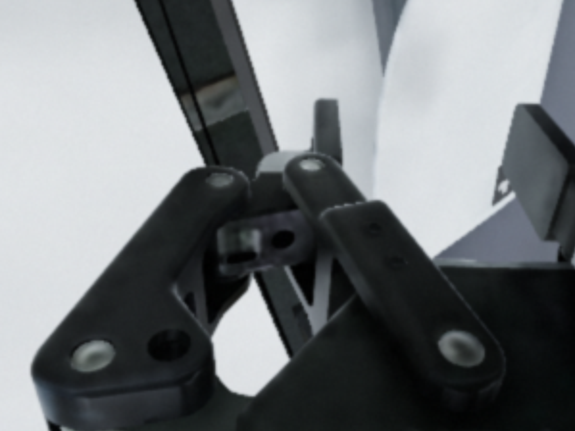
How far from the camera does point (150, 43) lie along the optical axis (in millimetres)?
169

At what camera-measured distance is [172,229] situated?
104 millimetres

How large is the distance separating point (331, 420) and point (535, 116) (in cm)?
10.9

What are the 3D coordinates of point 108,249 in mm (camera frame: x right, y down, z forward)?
(-62, 11, 208)

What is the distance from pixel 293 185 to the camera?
11.8cm

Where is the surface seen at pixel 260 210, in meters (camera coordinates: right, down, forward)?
(-0.005, -0.001, 0.119)

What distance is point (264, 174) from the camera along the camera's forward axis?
0.430ft

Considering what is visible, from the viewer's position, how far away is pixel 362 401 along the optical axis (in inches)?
3.01

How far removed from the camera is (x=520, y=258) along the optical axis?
11.86 inches

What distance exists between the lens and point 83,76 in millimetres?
167

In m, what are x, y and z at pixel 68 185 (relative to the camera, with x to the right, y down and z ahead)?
(-0.069, -0.010, 0.187)

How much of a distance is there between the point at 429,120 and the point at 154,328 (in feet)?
0.40

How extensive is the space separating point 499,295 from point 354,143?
124 mm

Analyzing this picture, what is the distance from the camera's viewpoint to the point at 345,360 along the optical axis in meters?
0.08

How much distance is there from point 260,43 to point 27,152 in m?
0.08

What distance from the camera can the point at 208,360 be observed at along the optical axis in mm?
81
